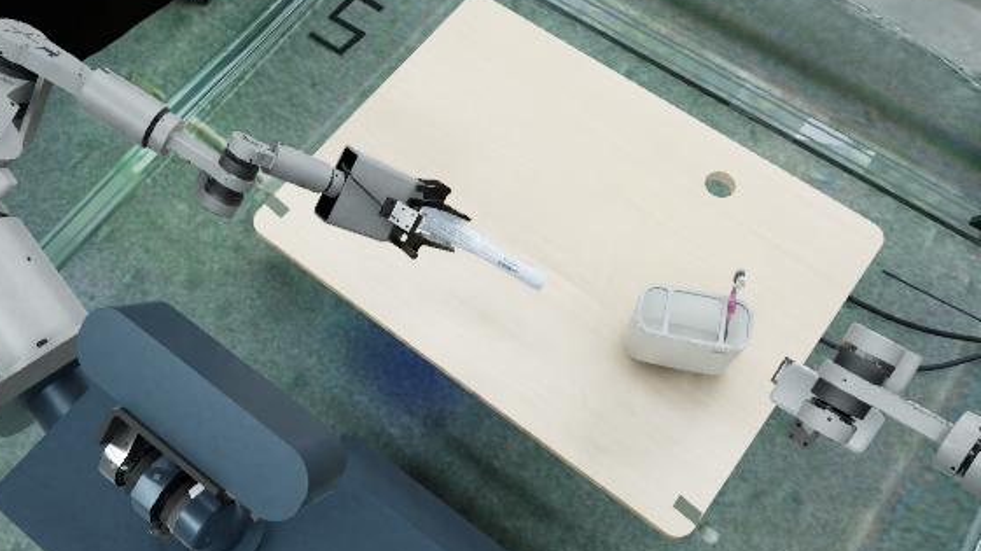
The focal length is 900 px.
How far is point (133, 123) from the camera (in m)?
1.017
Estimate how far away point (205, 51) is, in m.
2.303
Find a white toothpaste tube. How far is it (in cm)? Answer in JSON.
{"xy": [467, 244], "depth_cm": 123.4}
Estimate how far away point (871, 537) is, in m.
1.772
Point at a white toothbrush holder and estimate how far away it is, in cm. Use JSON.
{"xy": [691, 324], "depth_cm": 131.7}
